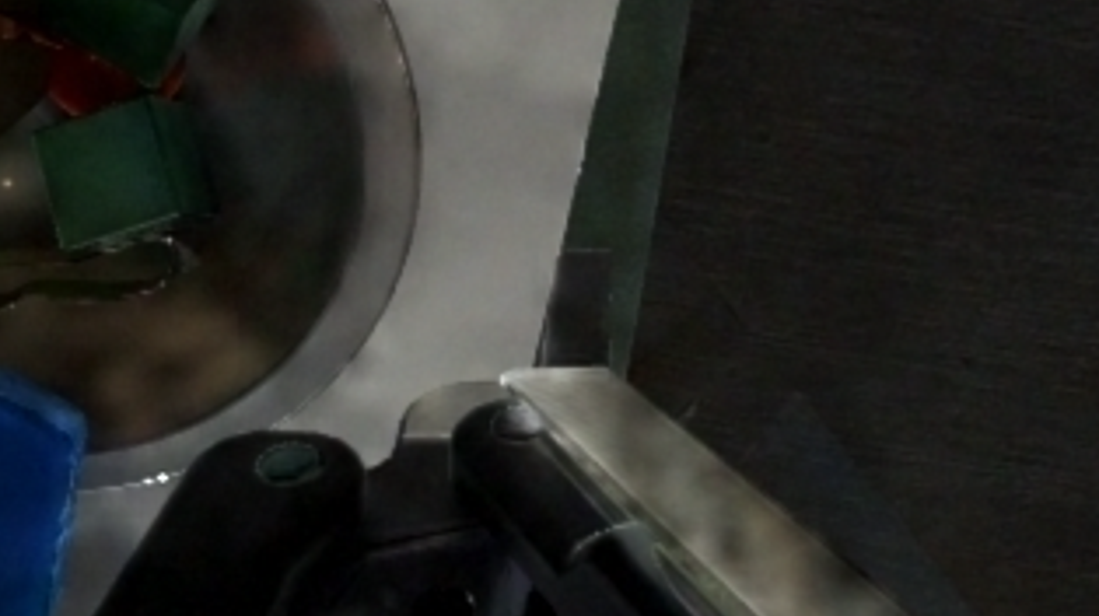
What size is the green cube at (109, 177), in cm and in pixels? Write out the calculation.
Actual size ≈ 3.8 cm
Endpoints: (48, 195), (205, 150)
Size in the image = √((205 − 48)² + (195 − 150)²) = 163 px
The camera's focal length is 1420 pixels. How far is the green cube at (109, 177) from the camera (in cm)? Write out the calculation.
Depth = focal length × actual size ÷ size in the image = 1420 × 3.8 ÷ 163 = 33.1 cm
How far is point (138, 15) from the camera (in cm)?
30.3
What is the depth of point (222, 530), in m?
0.104
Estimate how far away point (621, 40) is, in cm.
71.7
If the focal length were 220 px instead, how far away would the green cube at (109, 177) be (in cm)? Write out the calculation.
Depth = focal length × actual size ÷ size in the image = 220 × 3.8 ÷ 163 = 5.1 cm
